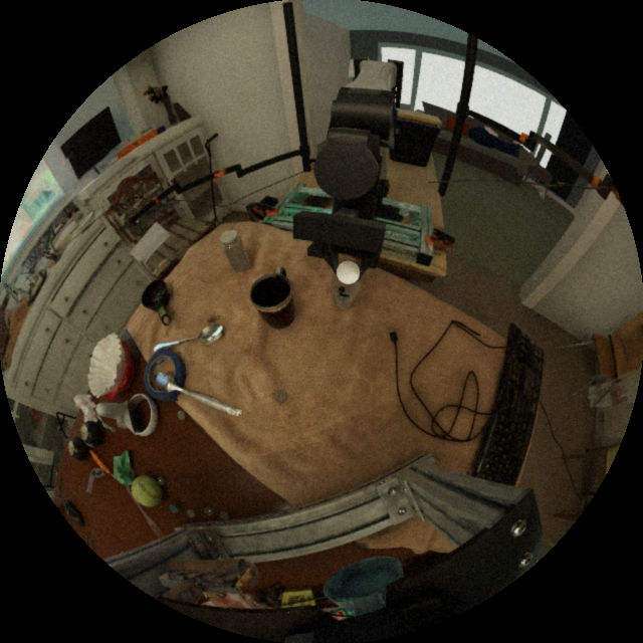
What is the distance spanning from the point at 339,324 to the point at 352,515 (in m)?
0.336

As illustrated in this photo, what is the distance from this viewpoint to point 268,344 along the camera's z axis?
0.413m

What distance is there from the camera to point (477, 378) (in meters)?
0.353

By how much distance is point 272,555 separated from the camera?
0.202m

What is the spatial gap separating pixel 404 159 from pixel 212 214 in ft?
5.641

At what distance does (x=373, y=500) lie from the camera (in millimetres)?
246

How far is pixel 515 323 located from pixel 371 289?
1.506 meters

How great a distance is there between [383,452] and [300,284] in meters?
0.365

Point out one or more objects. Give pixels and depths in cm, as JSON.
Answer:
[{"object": "metal frame rack", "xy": [399, 492], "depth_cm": 24.1}]

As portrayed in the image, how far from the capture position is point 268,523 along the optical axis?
0.231 meters

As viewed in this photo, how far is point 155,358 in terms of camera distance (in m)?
0.382

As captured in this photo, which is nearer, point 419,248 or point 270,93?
point 419,248

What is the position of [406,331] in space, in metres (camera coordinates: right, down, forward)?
(0.165, 0.019, 0.412)

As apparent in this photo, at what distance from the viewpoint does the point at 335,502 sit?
0.810 ft

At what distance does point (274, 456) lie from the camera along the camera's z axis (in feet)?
1.033

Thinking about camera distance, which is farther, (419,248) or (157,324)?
(419,248)

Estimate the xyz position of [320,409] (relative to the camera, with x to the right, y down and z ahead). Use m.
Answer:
(-0.001, 0.146, 0.350)

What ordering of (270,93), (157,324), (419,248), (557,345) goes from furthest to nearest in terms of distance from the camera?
(557,345)
(270,93)
(419,248)
(157,324)
